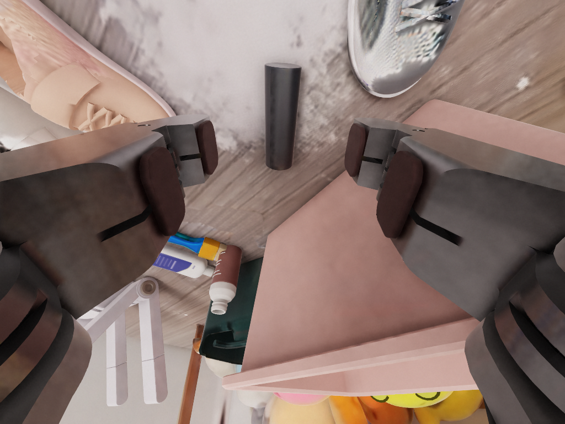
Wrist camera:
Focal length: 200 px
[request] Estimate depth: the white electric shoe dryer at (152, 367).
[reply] around 36.1cm
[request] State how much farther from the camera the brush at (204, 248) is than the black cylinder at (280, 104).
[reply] around 16.4cm
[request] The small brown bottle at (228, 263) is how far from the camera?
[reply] around 31.3cm
